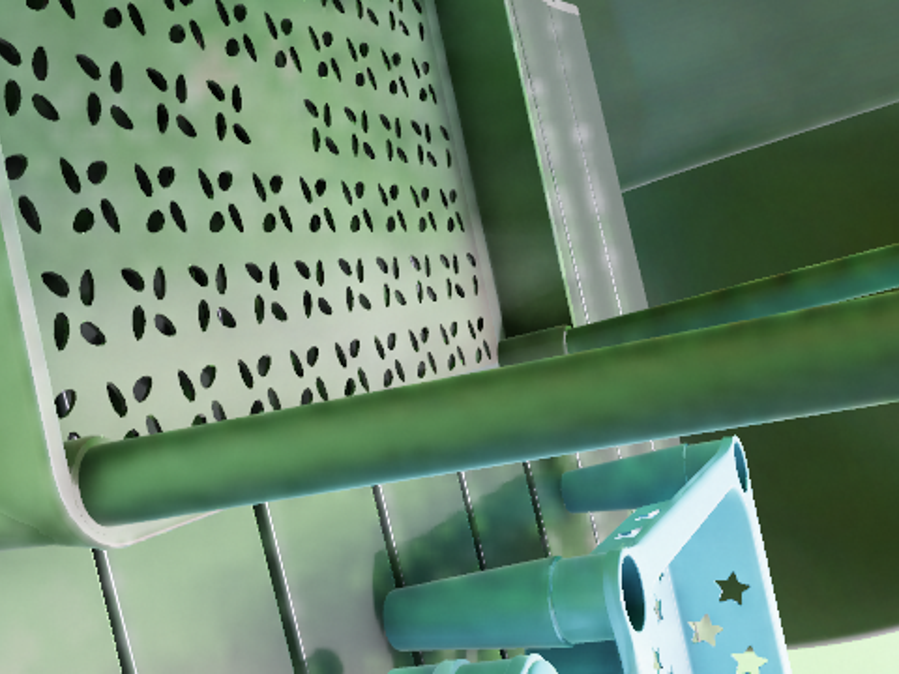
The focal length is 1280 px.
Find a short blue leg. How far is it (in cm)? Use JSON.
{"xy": [660, 480], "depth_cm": 47.6}
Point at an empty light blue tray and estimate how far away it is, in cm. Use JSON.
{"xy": [613, 588], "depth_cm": 31.6}
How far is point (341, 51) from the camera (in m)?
0.37
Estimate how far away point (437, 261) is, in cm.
40.3
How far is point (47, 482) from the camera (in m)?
0.19
